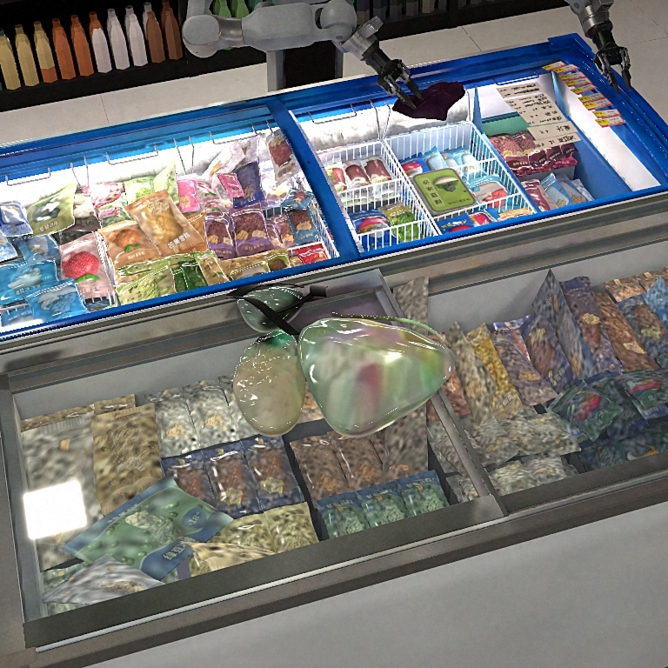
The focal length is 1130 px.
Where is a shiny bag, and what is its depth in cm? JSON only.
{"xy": [369, 380], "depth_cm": 219.3}
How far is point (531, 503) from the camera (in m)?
2.068
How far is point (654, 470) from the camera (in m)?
2.114
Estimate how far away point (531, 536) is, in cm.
203.1
